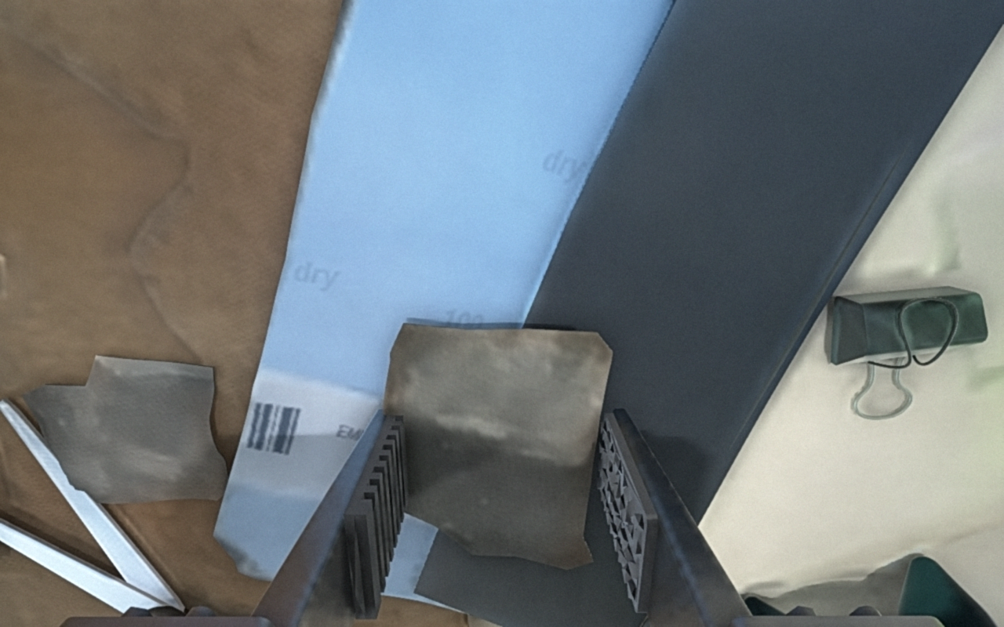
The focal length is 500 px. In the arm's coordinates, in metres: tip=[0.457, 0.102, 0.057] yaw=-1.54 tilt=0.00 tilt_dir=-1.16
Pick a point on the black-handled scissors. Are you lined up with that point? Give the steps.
Black-handled scissors: pixel (113, 538)
Going straight down, the gripper lands at: (501, 413)
Error right in the picture ≈ -0.124 m
Error up in the picture ≈ -0.046 m
Picture right, in the arm's axes = (cos(yaw), sin(yaw)) = (cos(-1.54), sin(-1.54)) = (0.031, -1.000)
Picture up, in the arm's axes = (-sin(yaw), cos(yaw)) = (1.000, 0.031)
Move = error right × picture right + error up × picture up = -0.124 × (0.031, -1.000) + (-0.046) × (1.000, 0.031) = (-0.050, 0.123) m
Target = tip + move = (0.457, 0.102) + (-0.050, 0.123) = (0.407, 0.225) m
Distance to move = √((-0.050)² + 0.123²) = 0.133 m
Lined up (within 0.02 m)? 0.133 ≥ 0.02, so no
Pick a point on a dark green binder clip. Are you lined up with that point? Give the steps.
Dark green binder clip: pixel (922, 326)
Going straight down, the gripper lands at: (501, 413)
Error right in the picture ≈ 0.111 m
Error up in the picture ≈ 0.030 m
Picture right, in the arm's axes = (cos(yaw), sin(yaw)) = (cos(-1.54), sin(-1.54)) = (0.031, -1.000)
Picture up, in the arm's axes = (-sin(yaw), cos(yaw)) = (1.000, 0.031)
Move = error right × picture right + error up × picture up = 0.111 × (0.031, -1.000) + 0.030 × (1.000, 0.031) = (0.033, -0.110) m
Target = tip + move = (0.457, 0.102) + (0.033, -0.110) = (0.490, -0.008) m
Distance to move = √(0.033² + (-0.110)²) = 0.115 m
Lined up (within 0.02 m)? 0.115 ≥ 0.02, so no
